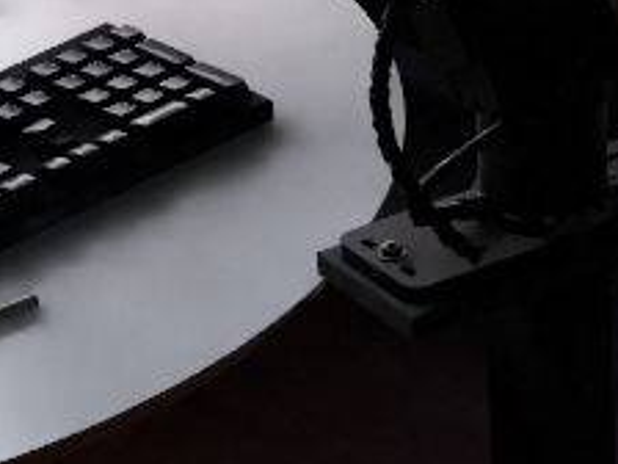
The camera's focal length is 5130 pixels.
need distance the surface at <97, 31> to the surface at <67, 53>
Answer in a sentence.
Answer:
From the surface at <97, 31> to the surface at <67, 53> it is 0.05 m.
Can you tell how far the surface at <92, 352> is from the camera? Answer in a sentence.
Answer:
The surface at <92, 352> has a depth from the camera of 2.44 m.
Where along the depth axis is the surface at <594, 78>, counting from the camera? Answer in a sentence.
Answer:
The surface at <594, 78> sits 2.46 m from the camera.
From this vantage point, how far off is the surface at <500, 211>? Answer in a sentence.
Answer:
The distance from the camera to the surface at <500, 211> is 2.47 m.
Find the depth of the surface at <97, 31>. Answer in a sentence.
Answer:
The camera's distance to the surface at <97, 31> comes out to 2.71 m.
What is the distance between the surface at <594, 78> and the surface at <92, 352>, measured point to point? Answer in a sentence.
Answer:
From the surface at <594, 78> to the surface at <92, 352> it is 0.27 m.
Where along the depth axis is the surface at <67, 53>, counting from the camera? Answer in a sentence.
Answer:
The distance between the lens and the surface at <67, 53> is 2.66 m.
